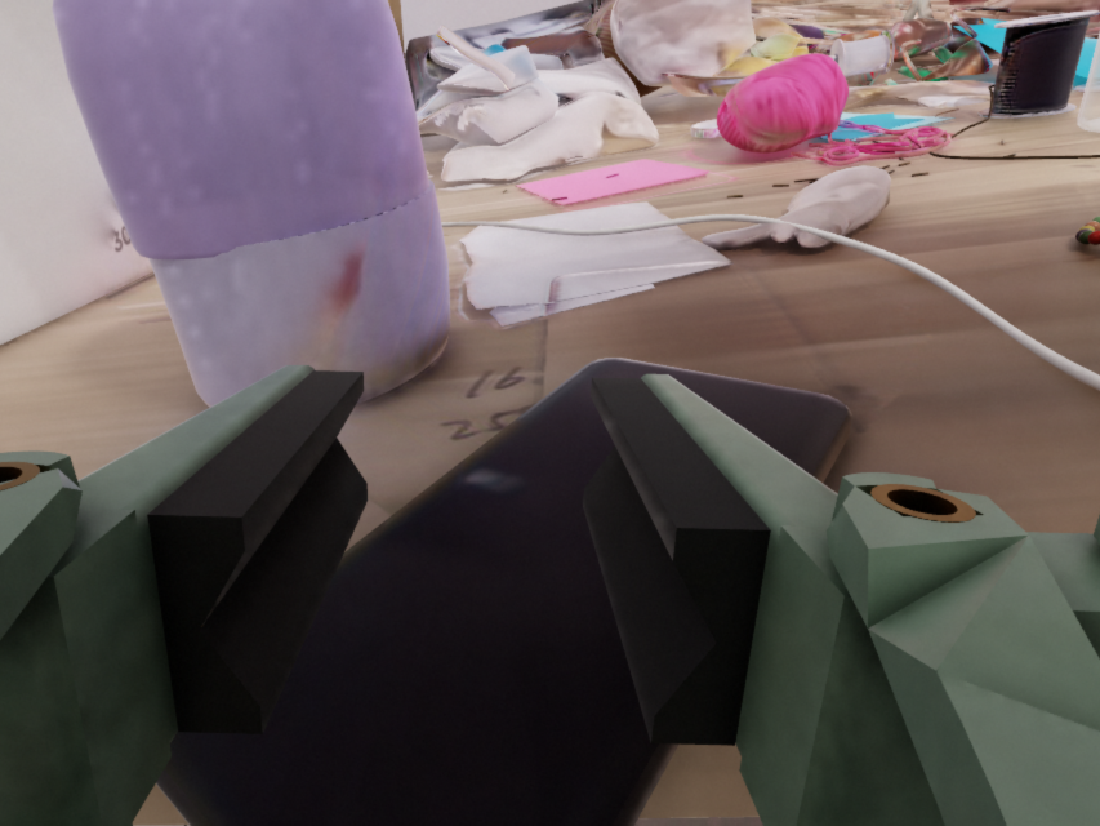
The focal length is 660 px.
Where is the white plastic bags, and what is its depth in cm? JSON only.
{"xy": [511, 112], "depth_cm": 59.1}
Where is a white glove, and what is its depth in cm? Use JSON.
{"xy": [842, 192], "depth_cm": 31.6}
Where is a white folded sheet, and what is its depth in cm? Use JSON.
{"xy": [610, 270], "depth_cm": 30.9}
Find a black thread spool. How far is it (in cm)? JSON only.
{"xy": [1054, 49], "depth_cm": 46.8}
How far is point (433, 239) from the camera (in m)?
0.229
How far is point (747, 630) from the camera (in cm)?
5.5
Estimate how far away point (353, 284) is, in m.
0.206
